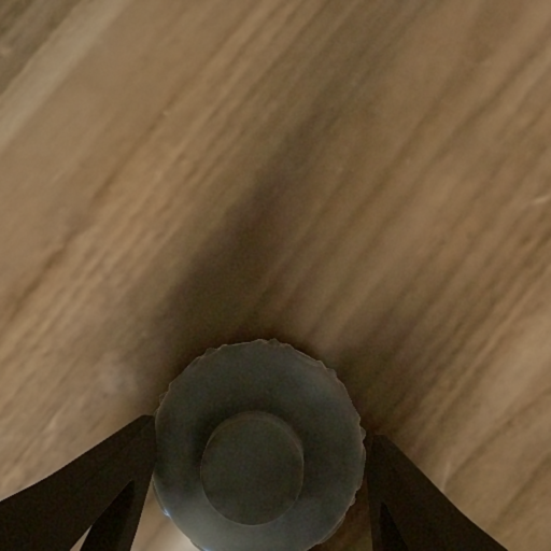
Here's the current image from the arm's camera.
the point at (87, 17) z-depth ... 137 millimetres
the point at (117, 353) camera depth ... 131 millimetres
the point at (182, 109) camera range ... 135 millimetres
measured depth of the point at (368, 239) ... 131 millimetres
the point at (187, 263) depth estimate ... 132 millimetres
